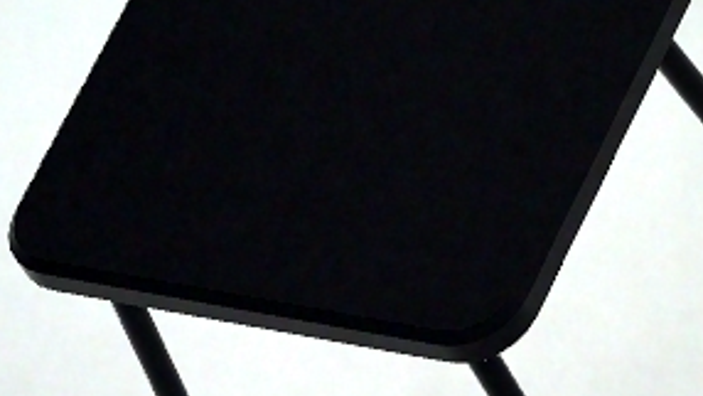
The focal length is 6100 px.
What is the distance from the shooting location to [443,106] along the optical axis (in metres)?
4.438

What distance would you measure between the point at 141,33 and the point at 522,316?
45.1 centimetres

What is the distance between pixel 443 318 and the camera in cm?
431.9

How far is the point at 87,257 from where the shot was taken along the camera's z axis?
14.716 feet

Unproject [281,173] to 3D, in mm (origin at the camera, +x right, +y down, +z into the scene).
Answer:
(-51, -18, 4461)

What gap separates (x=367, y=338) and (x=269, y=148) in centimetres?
19.7

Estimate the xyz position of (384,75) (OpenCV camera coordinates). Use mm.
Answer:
(24, -90, 4479)

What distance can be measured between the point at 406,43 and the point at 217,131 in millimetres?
155

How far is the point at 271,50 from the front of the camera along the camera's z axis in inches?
178.66

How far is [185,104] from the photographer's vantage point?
4539 mm

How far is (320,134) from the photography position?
4.469 metres

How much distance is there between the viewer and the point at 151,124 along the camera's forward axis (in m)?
4.540

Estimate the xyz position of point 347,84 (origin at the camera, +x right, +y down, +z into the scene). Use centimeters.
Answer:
(-0.3, -8.3, 448.8)

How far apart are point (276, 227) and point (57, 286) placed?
18.6cm

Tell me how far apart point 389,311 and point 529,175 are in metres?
0.141

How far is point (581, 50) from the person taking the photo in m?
4.420

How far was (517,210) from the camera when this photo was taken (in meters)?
4.353

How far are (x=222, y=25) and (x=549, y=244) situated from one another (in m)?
0.375
